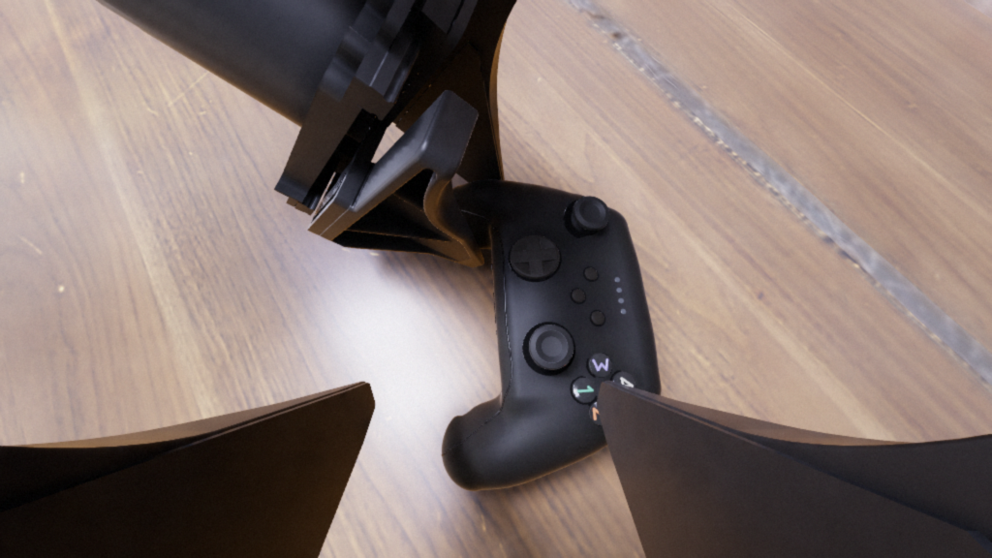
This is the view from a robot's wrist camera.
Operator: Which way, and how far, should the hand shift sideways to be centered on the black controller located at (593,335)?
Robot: Right 4.6 cm
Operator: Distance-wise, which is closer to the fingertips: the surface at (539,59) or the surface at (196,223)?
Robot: The surface at (196,223)
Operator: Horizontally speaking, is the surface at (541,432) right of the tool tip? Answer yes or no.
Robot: Yes
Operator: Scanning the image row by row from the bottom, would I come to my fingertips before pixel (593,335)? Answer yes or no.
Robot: Yes
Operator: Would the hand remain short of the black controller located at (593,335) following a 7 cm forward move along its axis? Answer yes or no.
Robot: No
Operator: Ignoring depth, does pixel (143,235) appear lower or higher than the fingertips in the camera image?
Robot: Higher
